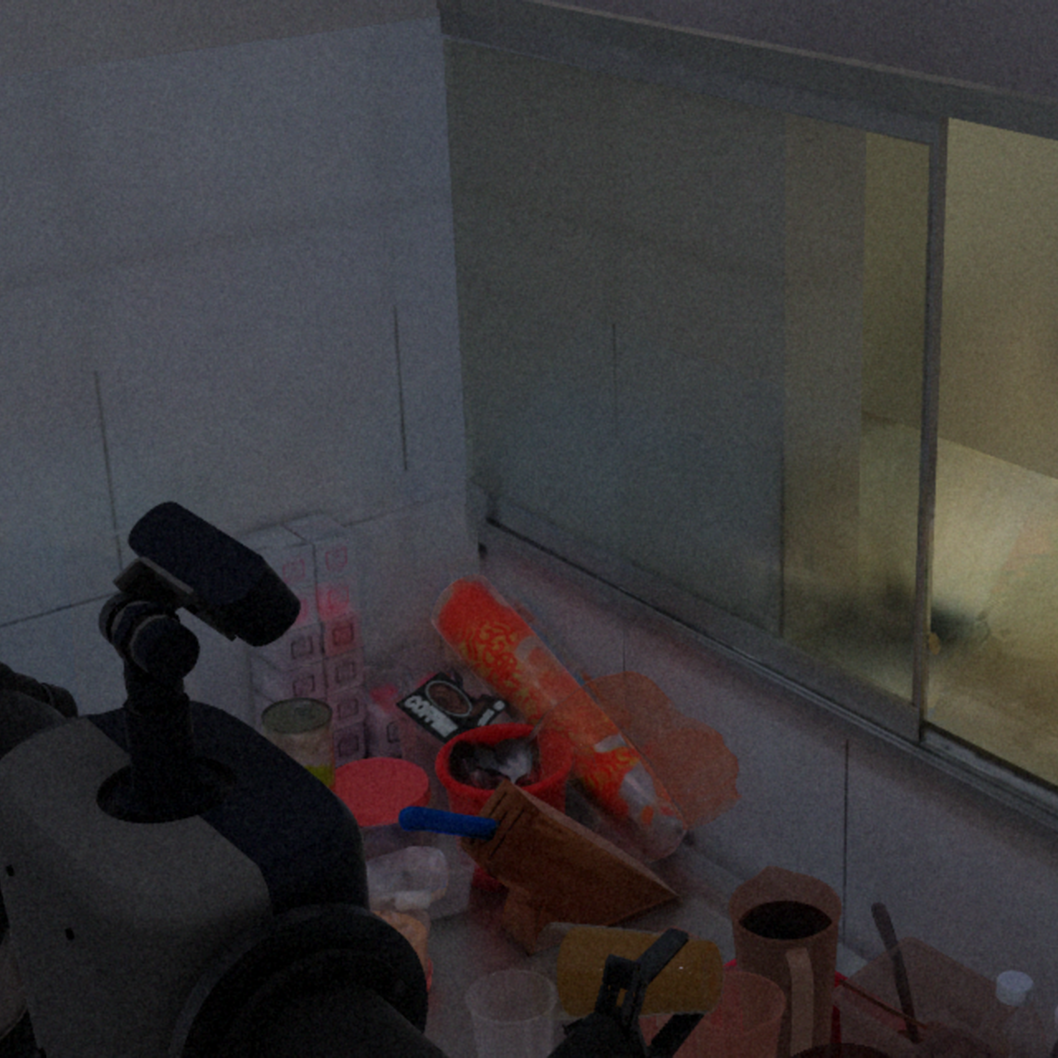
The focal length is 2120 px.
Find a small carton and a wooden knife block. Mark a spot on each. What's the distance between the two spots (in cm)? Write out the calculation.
Small carton: at (298, 652), depth ≈ 258.9 cm
Wooden knife block: at (559, 865), depth ≈ 236.6 cm
Gap in the image plane ≈ 39.2 cm
Depth gap = 258.9 - 236.6 = 22.3 cm
Distance = sqrt(gap in the image plane^2 + depth gap^2) = sqrt(39.2^2 + 22.3^2) = 45.1 cm
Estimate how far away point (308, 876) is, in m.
1.315
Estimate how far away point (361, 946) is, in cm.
131.3
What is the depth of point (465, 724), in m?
2.583
